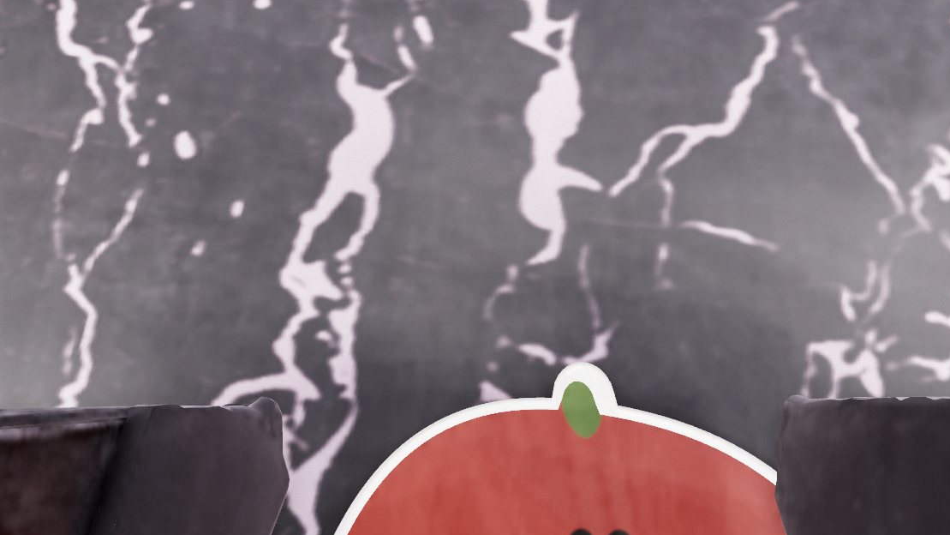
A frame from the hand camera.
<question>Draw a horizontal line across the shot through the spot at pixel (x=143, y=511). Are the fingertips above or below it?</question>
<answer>Above.</answer>
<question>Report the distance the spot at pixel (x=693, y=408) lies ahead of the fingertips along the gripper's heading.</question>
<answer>About 2.5 centimetres.</answer>
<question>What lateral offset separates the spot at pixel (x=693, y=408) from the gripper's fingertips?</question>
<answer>Right by 2.7 centimetres.</answer>
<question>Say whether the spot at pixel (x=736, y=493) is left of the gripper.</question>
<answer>No.</answer>
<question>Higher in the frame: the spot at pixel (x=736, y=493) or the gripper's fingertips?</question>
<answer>The gripper's fingertips.</answer>
